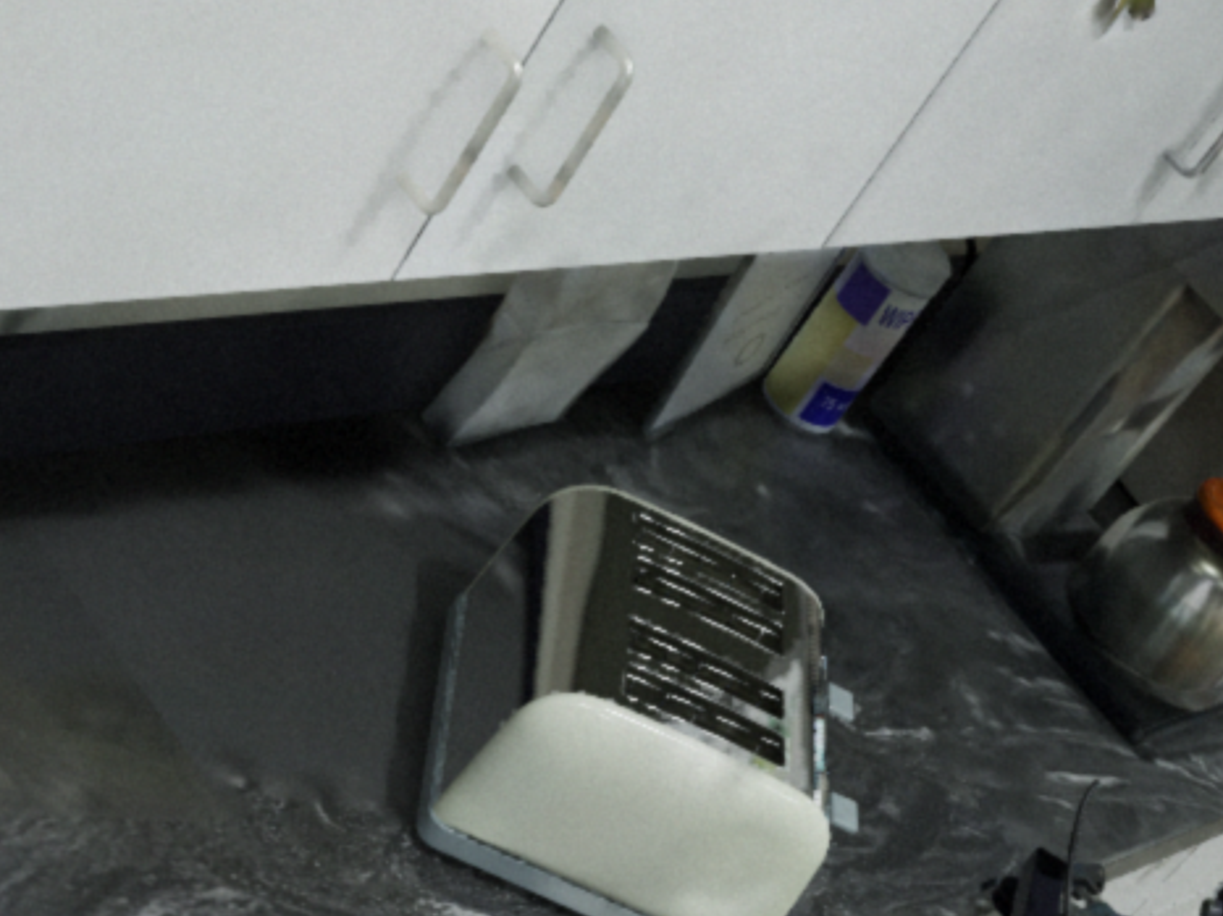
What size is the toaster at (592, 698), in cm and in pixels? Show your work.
Real size ≈ 33.4 cm
Edges: (444, 632), (857, 816)
Size in pixels = sqrt((857 - 444)^2 + (816 - 632)^2) = 452 px
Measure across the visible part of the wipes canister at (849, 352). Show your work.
Real size ≈ 8.0 cm
Edges: (806, 321), (876, 372)
Size in pixels = sqrt((876 - 806)^2 + (372 - 321)^2) = 87 px
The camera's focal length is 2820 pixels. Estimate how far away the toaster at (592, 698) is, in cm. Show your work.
Distance = focal length * real size / size in pixels = 2820 * 33.4 / 452 = 208.4 cm
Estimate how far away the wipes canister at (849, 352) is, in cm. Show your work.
Distance = focal length * real size / size in pixels = 2820 * 8.0 / 87 = 259.3 cm
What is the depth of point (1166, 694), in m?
2.58
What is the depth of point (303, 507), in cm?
214.8
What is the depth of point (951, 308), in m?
2.59
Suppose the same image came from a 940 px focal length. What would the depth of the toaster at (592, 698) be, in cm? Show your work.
Distance = focal length * real size / size in pixels = 940 * 33.4 / 452 = 69.5 cm
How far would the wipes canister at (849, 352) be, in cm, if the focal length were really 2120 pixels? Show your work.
Distance = focal length * real size / size in pixels = 2120 * 8.0 / 87 = 194.9 cm
